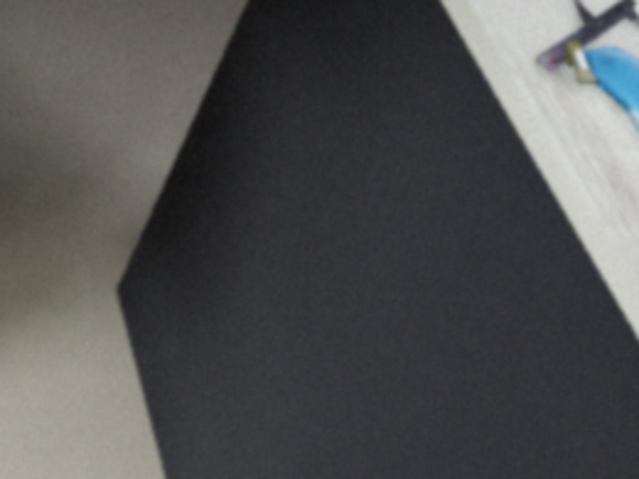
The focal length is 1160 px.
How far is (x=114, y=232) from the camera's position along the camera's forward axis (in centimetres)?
255.4

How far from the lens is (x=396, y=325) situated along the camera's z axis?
5.002 ft

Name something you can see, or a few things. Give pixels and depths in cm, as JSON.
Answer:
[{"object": "dark plastic hangers", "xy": [551, 57], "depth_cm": 140.0}, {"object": "blue cloth", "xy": [613, 79], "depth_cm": 141.8}]

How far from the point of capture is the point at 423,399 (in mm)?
1463

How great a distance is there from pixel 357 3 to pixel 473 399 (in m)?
0.606

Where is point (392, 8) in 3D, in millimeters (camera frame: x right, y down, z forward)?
(97, -310, 1580)

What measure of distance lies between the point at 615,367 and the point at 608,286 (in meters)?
0.083

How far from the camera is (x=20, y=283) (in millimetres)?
2338

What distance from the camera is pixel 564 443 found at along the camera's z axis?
1.241m

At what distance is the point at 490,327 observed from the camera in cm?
135.9

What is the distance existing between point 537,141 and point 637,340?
0.264 m

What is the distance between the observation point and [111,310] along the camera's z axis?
7.845ft

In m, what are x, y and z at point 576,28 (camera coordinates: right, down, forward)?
(0.325, -0.268, 1.503)

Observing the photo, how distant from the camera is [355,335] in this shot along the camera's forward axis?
1.611m
